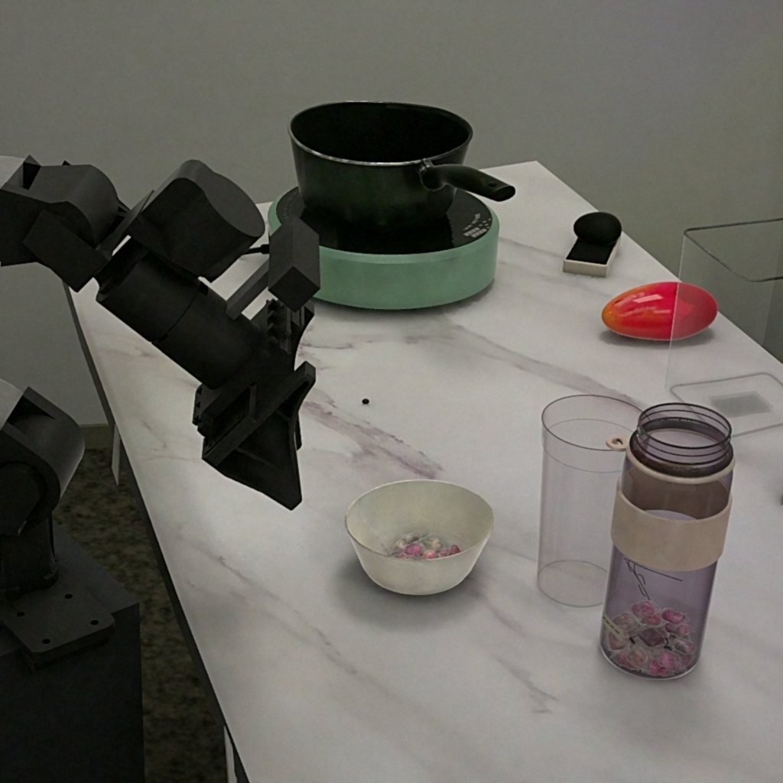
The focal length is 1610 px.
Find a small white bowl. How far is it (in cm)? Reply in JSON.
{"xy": [399, 519], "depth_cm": 133.4}
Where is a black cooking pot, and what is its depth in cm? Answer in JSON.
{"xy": [421, 151], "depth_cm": 183.3}
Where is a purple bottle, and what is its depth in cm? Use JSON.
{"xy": [645, 624], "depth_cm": 116.8}
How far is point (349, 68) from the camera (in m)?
2.730
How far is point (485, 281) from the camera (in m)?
1.760
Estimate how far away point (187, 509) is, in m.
1.368
